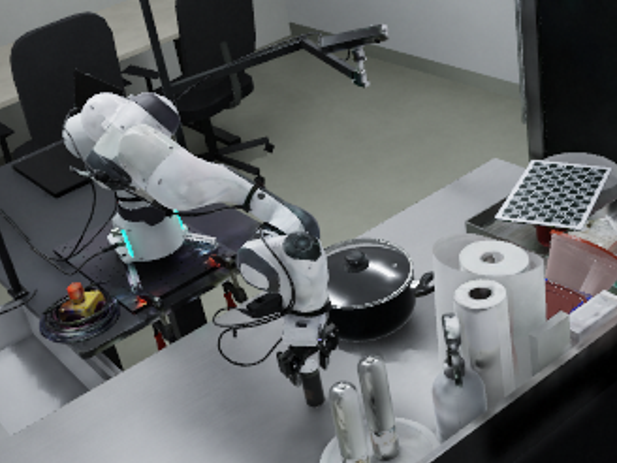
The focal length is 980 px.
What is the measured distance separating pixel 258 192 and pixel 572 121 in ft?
3.448

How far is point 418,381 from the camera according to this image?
2.000 metres

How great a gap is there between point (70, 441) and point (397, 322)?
726 millimetres

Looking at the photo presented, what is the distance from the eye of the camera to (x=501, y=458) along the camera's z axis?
1790 millimetres

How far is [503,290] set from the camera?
68.57 inches

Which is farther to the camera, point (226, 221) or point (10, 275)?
point (226, 221)

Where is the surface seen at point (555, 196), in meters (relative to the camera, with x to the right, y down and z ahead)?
(0.586, -0.083, 2.318)

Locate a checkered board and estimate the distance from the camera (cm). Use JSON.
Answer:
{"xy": [553, 189], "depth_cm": 235.0}

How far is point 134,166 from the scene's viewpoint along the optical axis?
72.90 inches

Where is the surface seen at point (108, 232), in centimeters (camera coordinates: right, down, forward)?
(-54.3, 0.2, 266.6)

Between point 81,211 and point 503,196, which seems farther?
point 81,211

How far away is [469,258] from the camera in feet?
6.045

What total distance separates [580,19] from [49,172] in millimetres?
1658

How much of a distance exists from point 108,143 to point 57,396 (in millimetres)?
834

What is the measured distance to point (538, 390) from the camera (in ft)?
5.890

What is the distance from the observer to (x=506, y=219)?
2260mm

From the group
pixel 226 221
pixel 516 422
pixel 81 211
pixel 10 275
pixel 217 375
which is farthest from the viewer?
pixel 81 211

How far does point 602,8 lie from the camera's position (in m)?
2.307
